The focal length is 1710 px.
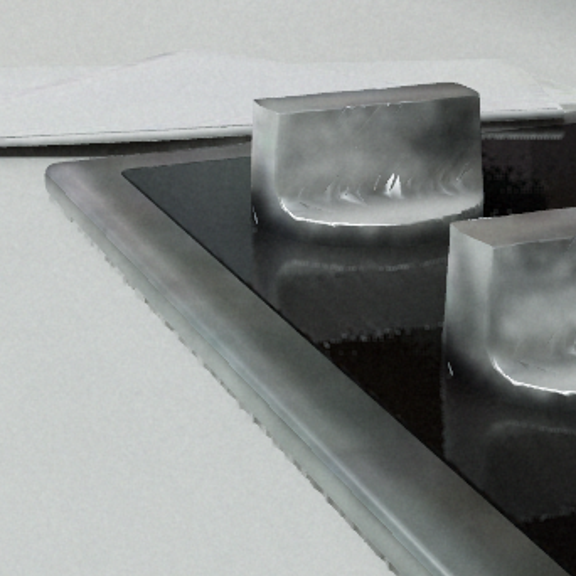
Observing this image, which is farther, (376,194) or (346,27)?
(346,27)

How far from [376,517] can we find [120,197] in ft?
0.450

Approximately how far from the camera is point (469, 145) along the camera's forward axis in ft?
0.975

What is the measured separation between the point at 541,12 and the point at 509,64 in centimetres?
10.5

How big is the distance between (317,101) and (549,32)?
231 millimetres

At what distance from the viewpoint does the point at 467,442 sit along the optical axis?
20.6 centimetres

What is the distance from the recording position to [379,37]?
1.636 ft

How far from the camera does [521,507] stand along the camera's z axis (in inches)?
7.45

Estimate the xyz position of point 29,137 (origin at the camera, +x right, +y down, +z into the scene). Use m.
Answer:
(-0.055, -0.032, 0.366)

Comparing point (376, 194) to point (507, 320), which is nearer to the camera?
point (507, 320)

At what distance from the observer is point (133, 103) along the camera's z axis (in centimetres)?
38.2

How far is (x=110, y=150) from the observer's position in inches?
14.65

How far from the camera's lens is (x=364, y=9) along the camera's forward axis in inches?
21.55

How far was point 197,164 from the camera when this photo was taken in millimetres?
336

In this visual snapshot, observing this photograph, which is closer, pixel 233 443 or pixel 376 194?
pixel 233 443

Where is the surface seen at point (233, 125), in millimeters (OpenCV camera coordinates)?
(-12, -35, 365)

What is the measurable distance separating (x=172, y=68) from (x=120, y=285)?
0.429ft
